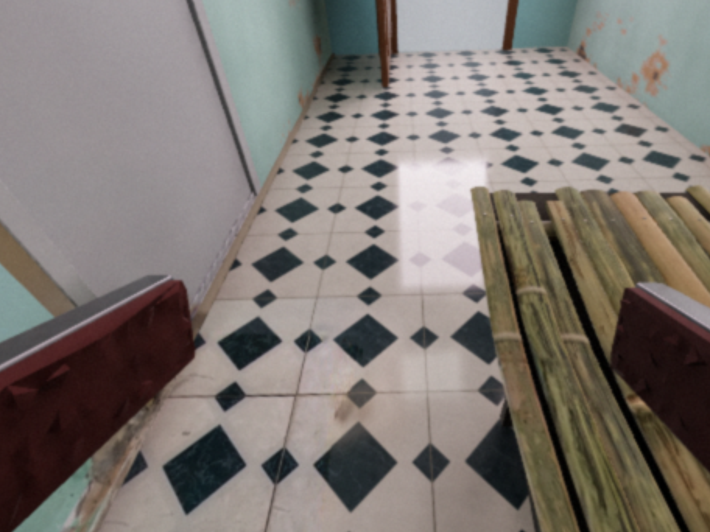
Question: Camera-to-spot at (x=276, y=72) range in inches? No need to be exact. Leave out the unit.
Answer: 71

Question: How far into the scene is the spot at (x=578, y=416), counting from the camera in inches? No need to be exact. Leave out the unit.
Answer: 10

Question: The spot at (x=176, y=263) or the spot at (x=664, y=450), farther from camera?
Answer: spot at (x=176, y=263)

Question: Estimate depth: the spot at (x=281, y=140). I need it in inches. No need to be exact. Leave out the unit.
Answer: 73

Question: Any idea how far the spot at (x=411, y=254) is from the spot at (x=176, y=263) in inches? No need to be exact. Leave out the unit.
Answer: 26

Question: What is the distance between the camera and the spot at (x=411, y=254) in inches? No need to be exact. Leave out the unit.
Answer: 48

